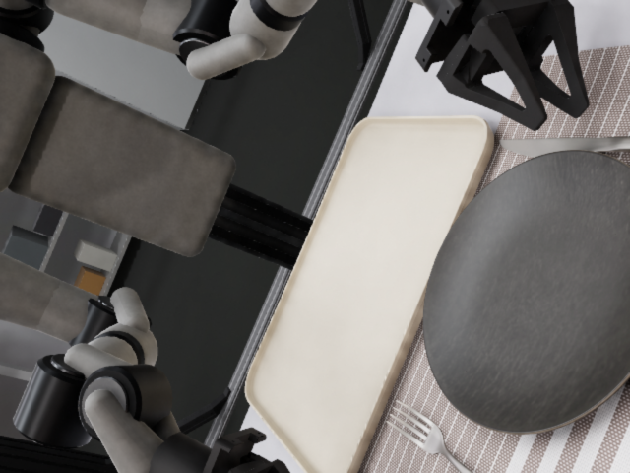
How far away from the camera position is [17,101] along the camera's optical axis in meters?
0.765

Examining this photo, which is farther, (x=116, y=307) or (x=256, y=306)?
(x=256, y=306)

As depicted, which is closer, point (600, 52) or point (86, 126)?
point (600, 52)

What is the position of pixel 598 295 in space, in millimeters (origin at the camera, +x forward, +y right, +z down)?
(409, 188, 39)

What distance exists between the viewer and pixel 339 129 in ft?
7.346

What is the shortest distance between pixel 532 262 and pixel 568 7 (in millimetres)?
185

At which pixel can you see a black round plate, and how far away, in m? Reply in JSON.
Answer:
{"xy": [556, 268], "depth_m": 0.447}

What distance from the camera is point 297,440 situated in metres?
0.653

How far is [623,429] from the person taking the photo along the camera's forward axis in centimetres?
37.2

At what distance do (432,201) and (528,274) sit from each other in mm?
159

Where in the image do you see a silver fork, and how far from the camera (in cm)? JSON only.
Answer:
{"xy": [434, 433], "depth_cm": 49.6}

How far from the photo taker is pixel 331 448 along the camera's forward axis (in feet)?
1.966

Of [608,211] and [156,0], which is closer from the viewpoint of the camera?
[608,211]

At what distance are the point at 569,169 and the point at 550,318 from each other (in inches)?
4.36

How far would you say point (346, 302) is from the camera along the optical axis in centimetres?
67.2

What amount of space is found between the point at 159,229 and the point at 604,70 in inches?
24.49

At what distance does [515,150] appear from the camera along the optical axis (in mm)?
536

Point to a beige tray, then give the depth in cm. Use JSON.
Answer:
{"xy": [382, 226], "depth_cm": 66.6}

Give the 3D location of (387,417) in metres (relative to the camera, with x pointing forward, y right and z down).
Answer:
(0.553, 0.065, 0.162)

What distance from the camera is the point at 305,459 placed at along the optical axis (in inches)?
24.52
